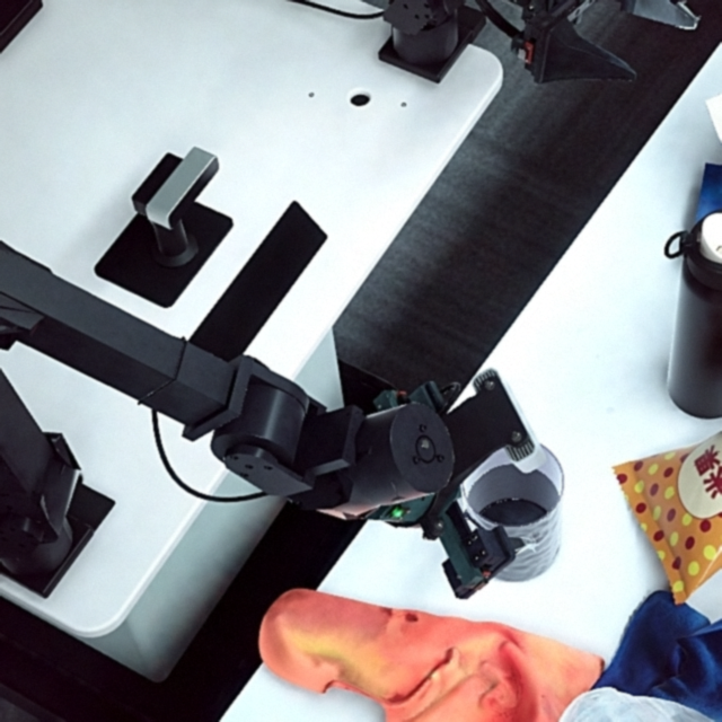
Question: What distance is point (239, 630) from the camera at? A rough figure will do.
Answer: Roughly 2.0m

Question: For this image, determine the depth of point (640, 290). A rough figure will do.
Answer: Roughly 1.5m

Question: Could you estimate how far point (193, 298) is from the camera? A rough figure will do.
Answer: Roughly 1.5m

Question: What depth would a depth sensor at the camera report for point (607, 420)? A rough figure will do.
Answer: Roughly 1.4m

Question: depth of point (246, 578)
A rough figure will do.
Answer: Roughly 2.0m

